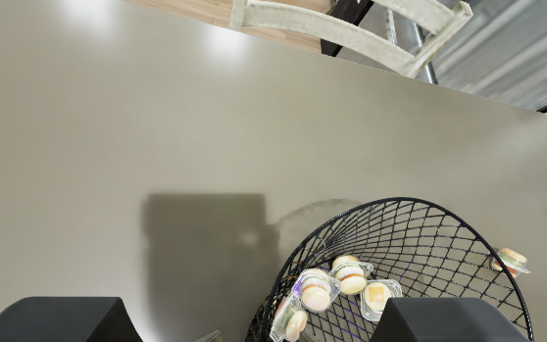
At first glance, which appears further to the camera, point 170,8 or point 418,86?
point 170,8

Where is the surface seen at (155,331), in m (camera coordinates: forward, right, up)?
(0.197, -0.088, -0.120)

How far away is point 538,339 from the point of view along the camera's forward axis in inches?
12.44

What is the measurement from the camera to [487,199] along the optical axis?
1.254 feet

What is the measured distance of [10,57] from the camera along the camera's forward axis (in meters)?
0.241

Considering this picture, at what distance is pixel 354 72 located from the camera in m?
0.393

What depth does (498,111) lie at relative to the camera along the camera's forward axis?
482mm

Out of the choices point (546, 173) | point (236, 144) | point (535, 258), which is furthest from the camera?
point (546, 173)

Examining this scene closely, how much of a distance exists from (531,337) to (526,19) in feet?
2.669

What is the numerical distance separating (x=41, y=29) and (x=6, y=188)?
160 millimetres

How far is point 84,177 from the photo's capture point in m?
0.223

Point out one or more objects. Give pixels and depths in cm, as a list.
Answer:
- black mesh basket [277, 284]: 13.9 cm
- wrapped snack [315, 283]: 21.9 cm
- wooden chair [444, 18]: 53.0 cm

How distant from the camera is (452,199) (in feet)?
1.177

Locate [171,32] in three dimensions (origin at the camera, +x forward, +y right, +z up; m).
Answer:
(0.311, -0.116, 0.155)

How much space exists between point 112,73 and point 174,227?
0.544ft

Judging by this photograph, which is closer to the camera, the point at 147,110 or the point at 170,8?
the point at 147,110

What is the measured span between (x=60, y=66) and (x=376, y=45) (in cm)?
56.4

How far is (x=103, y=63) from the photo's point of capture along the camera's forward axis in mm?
269
